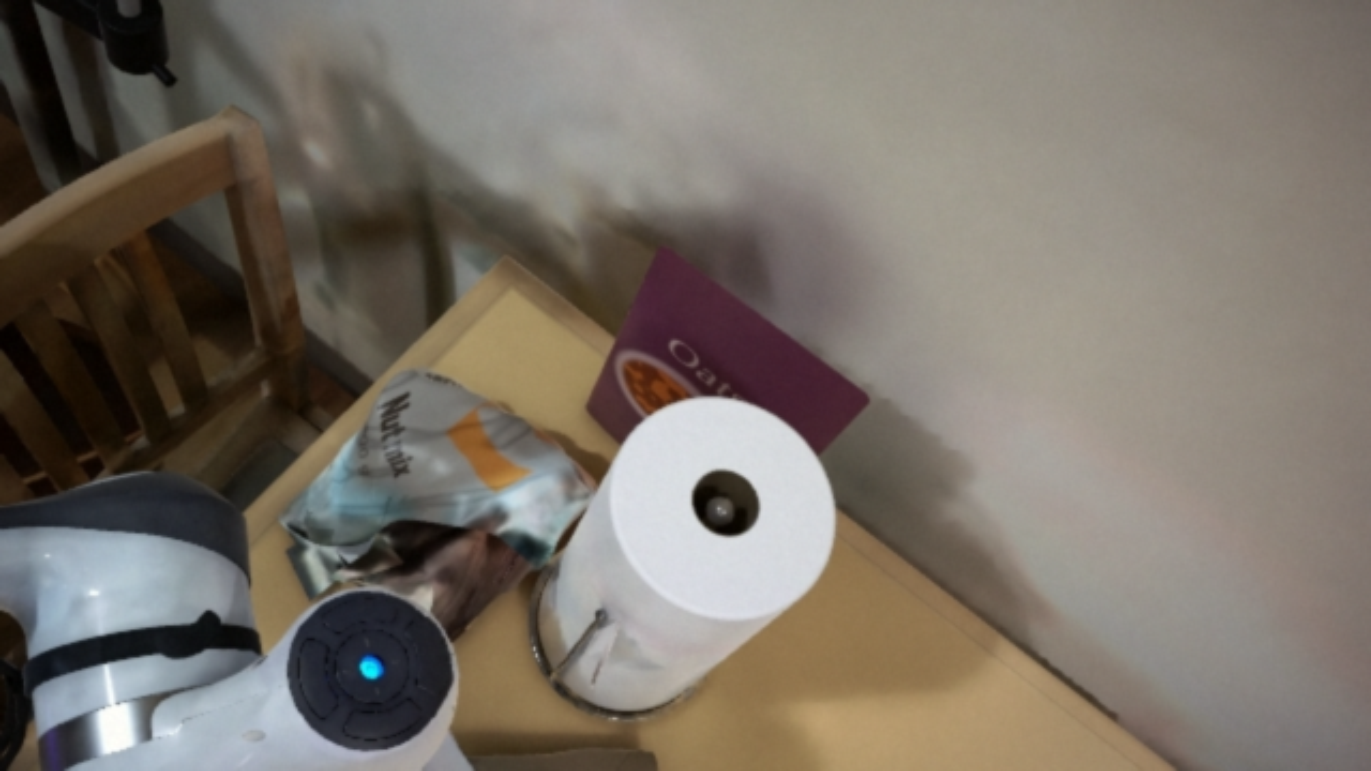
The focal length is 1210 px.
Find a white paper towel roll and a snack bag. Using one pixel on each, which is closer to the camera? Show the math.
White paper towel roll: pixel (690, 585), depth ≈ 69.0 cm
Snack bag: pixel (446, 465), depth ≈ 86.6 cm
Comparison: 69.0 < 86.6
Closer: white paper towel roll
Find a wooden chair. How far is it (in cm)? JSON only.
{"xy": [125, 202], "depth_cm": 91.5}
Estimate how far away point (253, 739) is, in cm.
50.1
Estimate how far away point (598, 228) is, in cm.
111.0
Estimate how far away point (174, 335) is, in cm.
106.8
